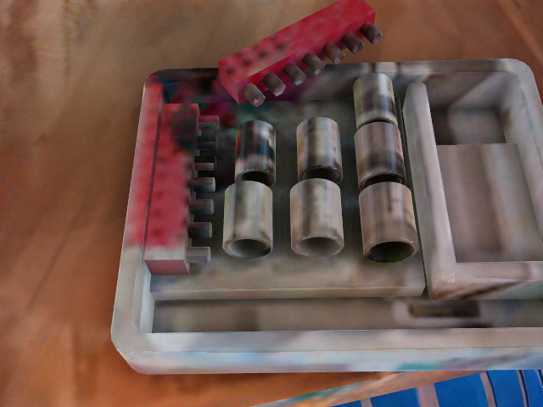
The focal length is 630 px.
The metallic socket at (323, 164) is how far from the camera? Roughly is fine. -> 0.22m.
Please report the distance between the lens and the red bit holder at (165, 210). Roughly is fine. -> 0.21m.
What's the z-distance of pixel (338, 41) from the camera? Roughly is fine. -> 0.24m.
depth check: pixel (391, 299) beyond pixel (446, 102)? True or false? -> False.
What is the true 3D distance from the metallic socket at (323, 164) to pixel (397, 315)? Roughly is fine. -> 0.06m.
So how far away from us is pixel (397, 315) in this picture? Roughly is fine. -> 0.21m.
Quick one: depth of pixel (485, 188)? Roughly is fine. -> 0.23m.
What distance separates pixel (310, 213) from the camera? Roughly is fine. -> 0.21m.
